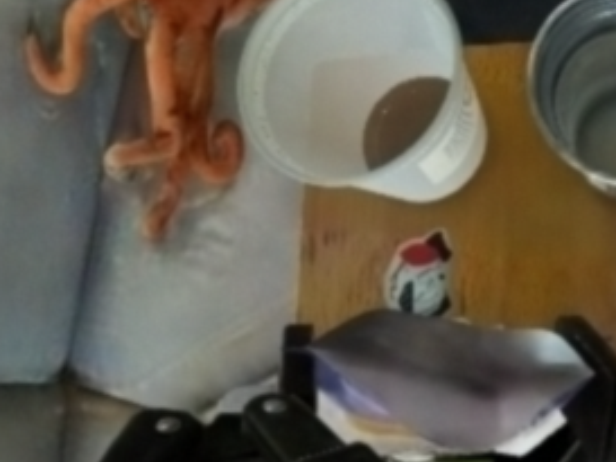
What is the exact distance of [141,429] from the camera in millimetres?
111

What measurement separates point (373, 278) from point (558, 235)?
12.4 cm

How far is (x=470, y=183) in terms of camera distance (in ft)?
1.420

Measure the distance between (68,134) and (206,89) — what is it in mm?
300

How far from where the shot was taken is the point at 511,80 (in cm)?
43.0

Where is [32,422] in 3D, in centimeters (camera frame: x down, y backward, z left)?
(35.2, -117.4, 51.1)

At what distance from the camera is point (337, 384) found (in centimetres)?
15.0

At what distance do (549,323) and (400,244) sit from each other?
110mm

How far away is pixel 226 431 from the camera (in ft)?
0.399

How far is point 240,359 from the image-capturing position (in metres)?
1.135

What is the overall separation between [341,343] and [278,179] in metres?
1.012

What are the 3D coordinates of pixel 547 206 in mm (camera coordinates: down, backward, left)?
(-16, -409, -148)

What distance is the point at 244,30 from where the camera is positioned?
1.214 m

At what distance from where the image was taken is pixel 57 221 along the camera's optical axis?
46.30 inches

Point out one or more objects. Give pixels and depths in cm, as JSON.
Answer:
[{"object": "packet", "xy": [463, 391], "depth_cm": 14.0}, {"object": "translucent plastic tub", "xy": [407, 129], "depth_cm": 45.5}, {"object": "metal cup", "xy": [608, 116], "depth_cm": 39.7}]
